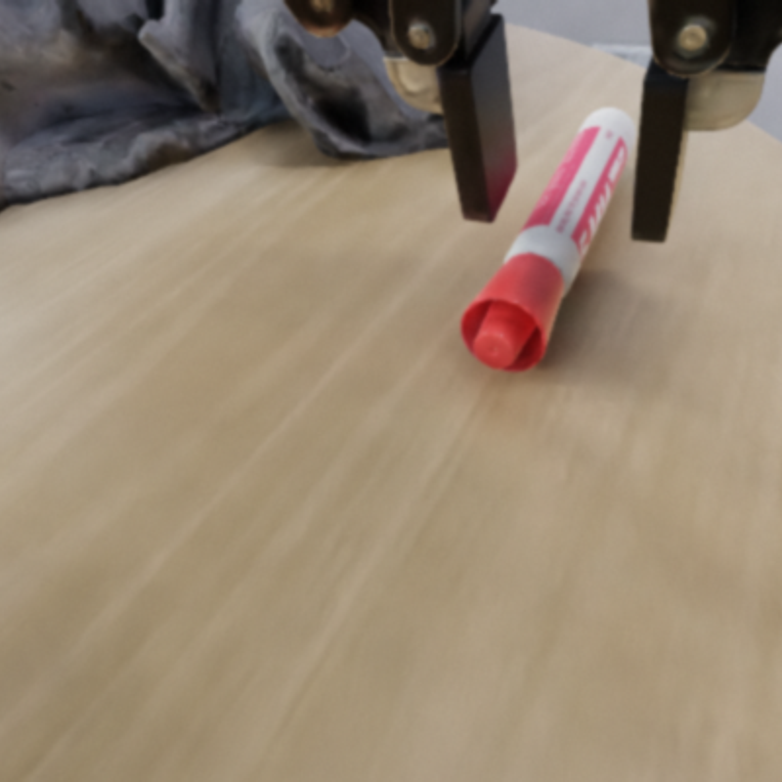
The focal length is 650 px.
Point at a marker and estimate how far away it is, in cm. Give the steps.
Position in the image: (591, 169)
Edge pixels: (551, 180), (605, 211)
Size in the image = √((605 − 551)² + (211 − 180)²) = 62 px
Actual size ≈ 1.7 cm
Distance from the camera = focal length × actual size ÷ size in the image = 650 × 1.7 ÷ 62 = 17.8 cm
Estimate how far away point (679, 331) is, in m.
0.149
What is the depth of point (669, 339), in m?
0.147
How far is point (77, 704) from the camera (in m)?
0.091
